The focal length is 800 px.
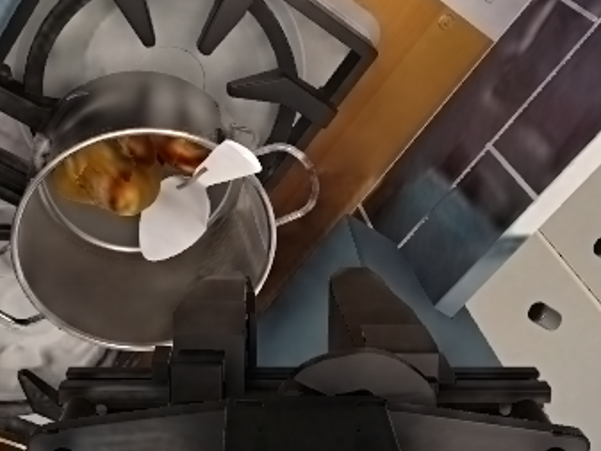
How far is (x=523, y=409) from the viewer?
163 mm

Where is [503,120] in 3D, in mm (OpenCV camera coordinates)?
(85, -44, 344)

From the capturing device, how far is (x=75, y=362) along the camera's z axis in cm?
41.6

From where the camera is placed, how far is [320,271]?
340 millimetres

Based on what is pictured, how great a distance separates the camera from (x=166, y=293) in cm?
33.3

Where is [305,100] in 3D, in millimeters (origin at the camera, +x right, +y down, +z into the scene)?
(2, -52, 336)

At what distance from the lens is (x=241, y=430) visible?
0.446ft

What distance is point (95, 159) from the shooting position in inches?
11.10

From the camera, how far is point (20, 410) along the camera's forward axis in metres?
0.402

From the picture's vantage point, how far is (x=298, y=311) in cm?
33.7

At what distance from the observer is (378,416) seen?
142 millimetres
